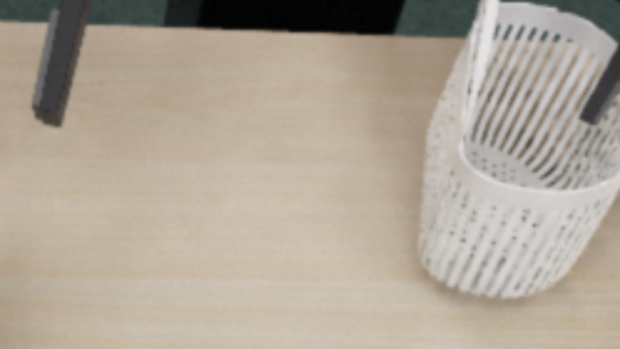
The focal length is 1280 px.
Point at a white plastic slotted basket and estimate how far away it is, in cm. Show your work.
Location: (446, 145)
Opposite edges: (473, 294), (582, 20)
Size in pixels = sqrt((582 - 473)^2 + (294 - 20)^2) = 295 px
Actual size: about 16.0 cm
Distance from the camera = focal length * actual size / size in pixels = 1280 * 16.0 / 295 = 69.4 cm
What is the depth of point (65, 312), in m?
0.627
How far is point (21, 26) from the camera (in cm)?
76.5
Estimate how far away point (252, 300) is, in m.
0.645
